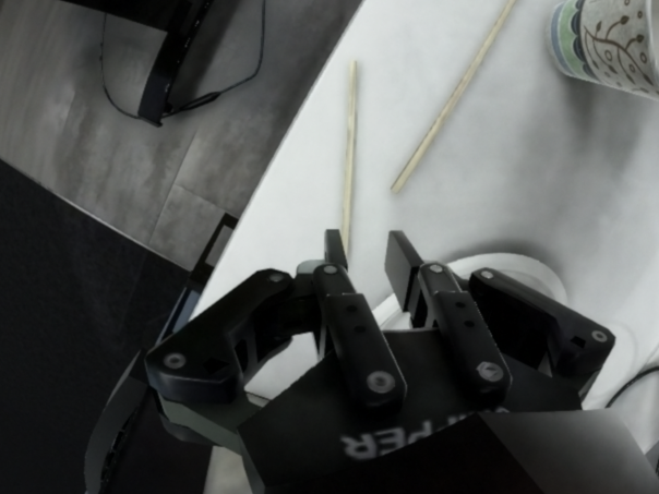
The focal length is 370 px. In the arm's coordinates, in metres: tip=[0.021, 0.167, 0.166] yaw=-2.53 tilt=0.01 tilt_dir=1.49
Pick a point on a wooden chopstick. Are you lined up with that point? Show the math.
Wooden chopstick: at (344, 231)
Spot straight below the gripper: (342, 194)
Gap right in the image: about 0.003 m
Gap up in the image: about -0.025 m
Image right, in the arm's axes = (cos(yaw), sin(yaw)) = (cos(-2.53), sin(-2.53)) = (-0.819, -0.574)
Image up, in the arm's axes = (-sin(yaw), cos(yaw)) = (0.574, -0.819)
Move = gap right * image right + gap up * image up = 0.003 * (-0.819, -0.574) + (-0.025) * (0.574, -0.819) = (-0.017, 0.019) m
Target = tip + move = (0.021, 0.167) + (-0.017, 0.019) = (0.004, 0.186) m
Length of the move = sqrt((-0.017)^2 + 0.019^2) = 0.025 m
Lined up (within 0.02 m)? 0.025 >= 0.02, so no
